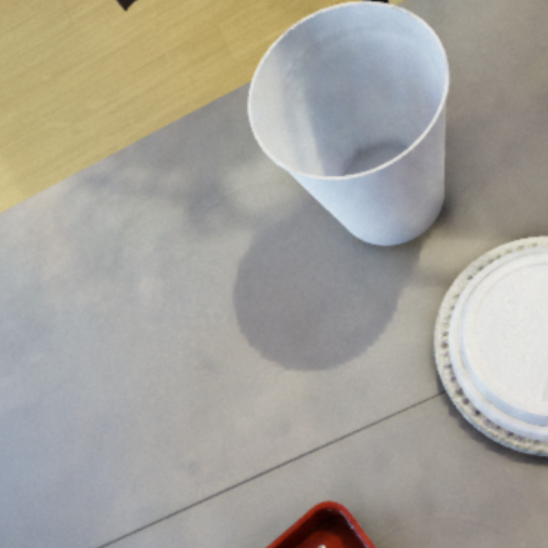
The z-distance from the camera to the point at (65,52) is 63 in.
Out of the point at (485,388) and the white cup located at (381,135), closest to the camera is the point at (485,388).
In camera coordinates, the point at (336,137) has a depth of 17 in.
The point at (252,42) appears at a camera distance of 58 in.
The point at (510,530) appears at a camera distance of 14 in.
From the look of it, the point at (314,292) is 17 in from the camera.
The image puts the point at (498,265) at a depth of 15 in.
